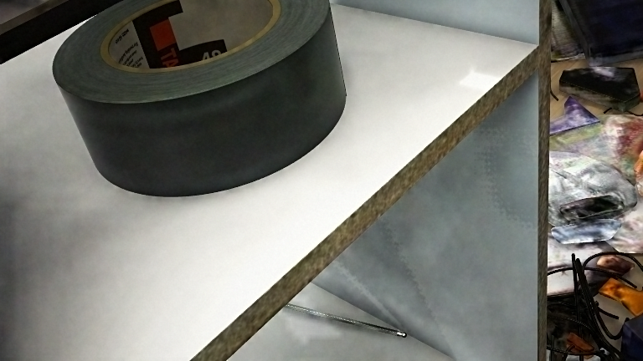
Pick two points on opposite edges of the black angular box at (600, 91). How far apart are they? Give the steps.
Physical size ≈ 14.1 cm
Edges: (561, 91), (639, 91)
Size in the image = 639 − 561 = 78 px
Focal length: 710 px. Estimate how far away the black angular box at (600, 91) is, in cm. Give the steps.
Depth = focal length × physical size ÷ size in the image = 710 × 14.1 ÷ 78 = 128.3 cm
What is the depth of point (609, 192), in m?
1.134
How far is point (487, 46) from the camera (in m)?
0.358
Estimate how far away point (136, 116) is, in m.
0.280
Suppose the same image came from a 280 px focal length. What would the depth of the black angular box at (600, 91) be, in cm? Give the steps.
Depth = focal length × physical size ÷ size in the image = 280 × 14.1 ÷ 78 = 50.6 cm
